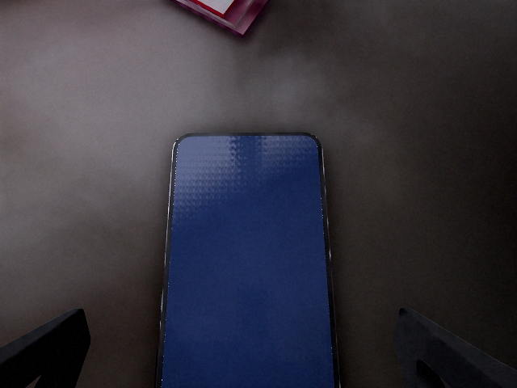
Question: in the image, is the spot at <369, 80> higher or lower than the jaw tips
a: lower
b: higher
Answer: b

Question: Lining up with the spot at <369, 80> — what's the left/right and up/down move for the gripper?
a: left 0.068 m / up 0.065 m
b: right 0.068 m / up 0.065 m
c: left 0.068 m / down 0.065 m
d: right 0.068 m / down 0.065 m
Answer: b

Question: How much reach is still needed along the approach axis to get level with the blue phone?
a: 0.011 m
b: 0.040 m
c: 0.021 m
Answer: b

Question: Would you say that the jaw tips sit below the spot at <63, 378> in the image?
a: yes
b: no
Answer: b

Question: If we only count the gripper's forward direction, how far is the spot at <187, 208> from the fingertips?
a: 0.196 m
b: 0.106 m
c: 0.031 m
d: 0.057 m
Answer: d

